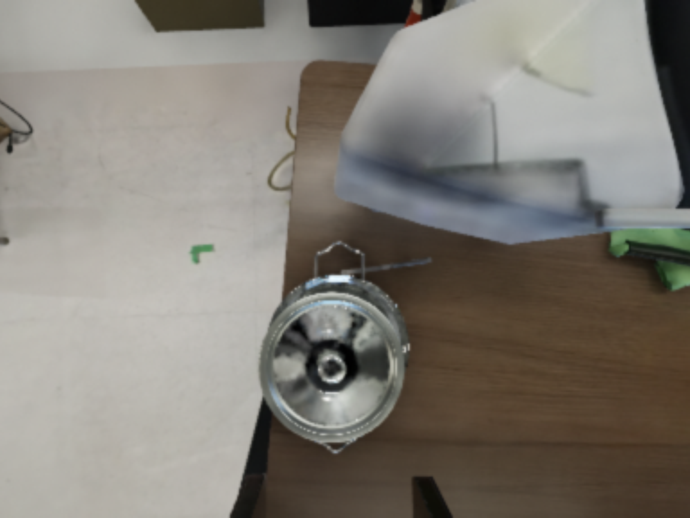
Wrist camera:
### Is the separation between the round silver cookware at (354, 380) and the camera under 29 cm? (yes/no)
Yes.

### The white angular block at (595, 105) and the point at (322, 430): which one is nearer to the camera?
white angular block at (595, 105)

### What's the range from the camera to the silver pot at (398, 319)? Use centimeters. Number only.
21.0

### whether the point at (586, 132) is farther from the viewer than the point at (633, 263)
(yes/no)
No.

